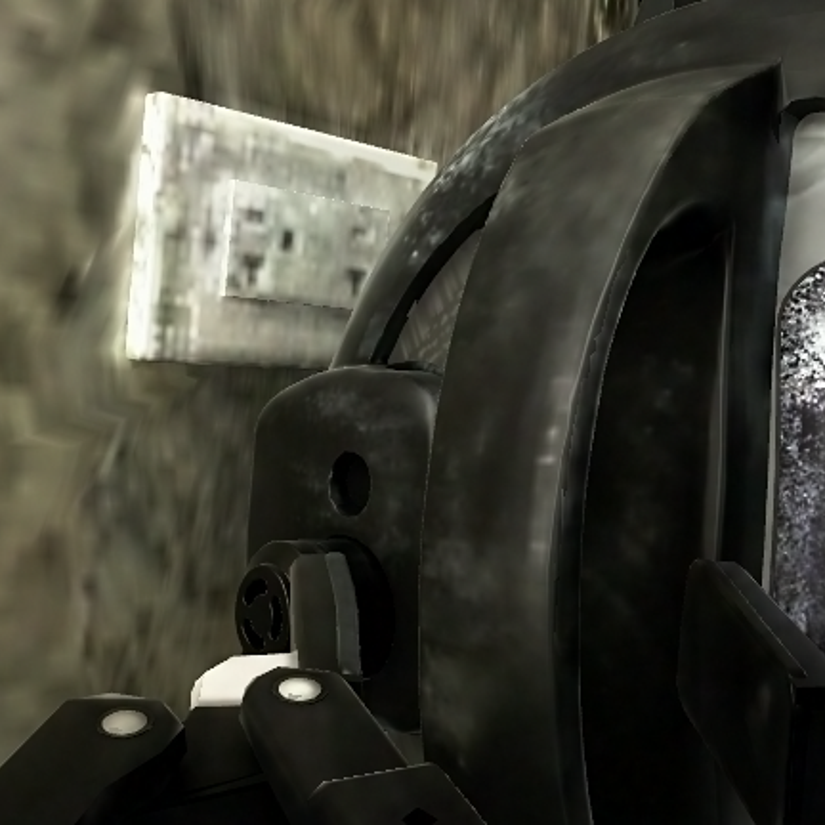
> Give the straight-line distance between the spot at (747, 25) and the tool tip. Report lengths in cm.
Around 11.7 cm
> How much reach is still needed along the approach axis to get level with the spot at (356, 556)? Report lengths in cm.
Around 7.5 cm
> Give the up/down error between the gripper's forward axis and the spot at (505, 253), measured in the wrist camera view. Report lengths in cm.
Up: 4.9 cm
